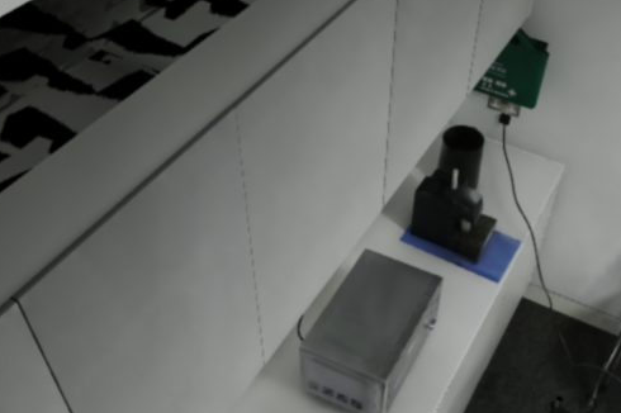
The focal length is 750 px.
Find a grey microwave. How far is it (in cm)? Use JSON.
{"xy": [373, 357], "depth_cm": 220.1}
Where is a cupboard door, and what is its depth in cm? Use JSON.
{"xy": [103, 309], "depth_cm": 106.8}
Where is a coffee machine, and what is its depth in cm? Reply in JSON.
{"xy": [441, 208], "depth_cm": 273.8}
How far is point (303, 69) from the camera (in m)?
1.354
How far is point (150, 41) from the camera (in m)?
1.057
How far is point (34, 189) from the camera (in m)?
0.877
